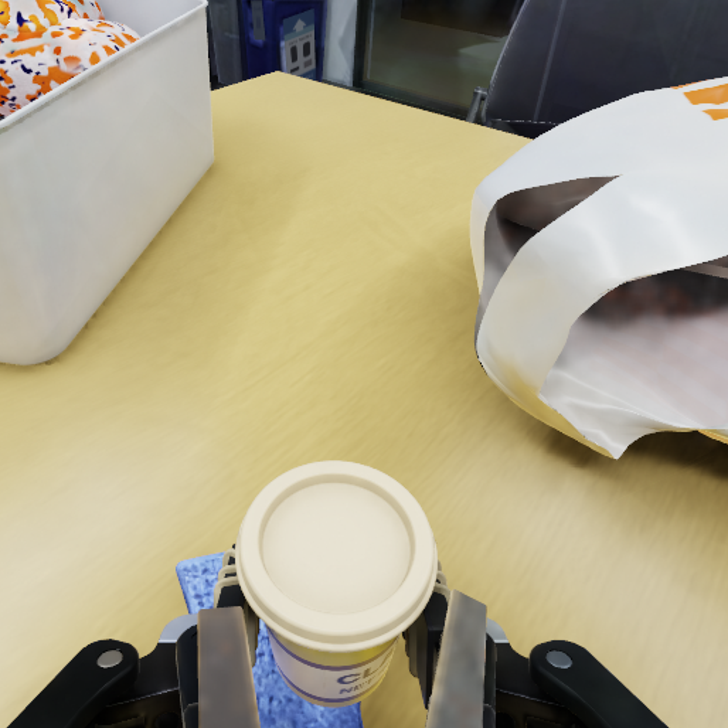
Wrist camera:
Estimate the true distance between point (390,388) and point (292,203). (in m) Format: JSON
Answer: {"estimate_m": 0.268}
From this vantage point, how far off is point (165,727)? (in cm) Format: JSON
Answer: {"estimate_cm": 13.5}
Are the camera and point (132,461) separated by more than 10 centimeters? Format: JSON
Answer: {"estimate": true}
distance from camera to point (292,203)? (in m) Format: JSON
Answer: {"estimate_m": 0.583}
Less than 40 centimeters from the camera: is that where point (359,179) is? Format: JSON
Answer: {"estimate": false}
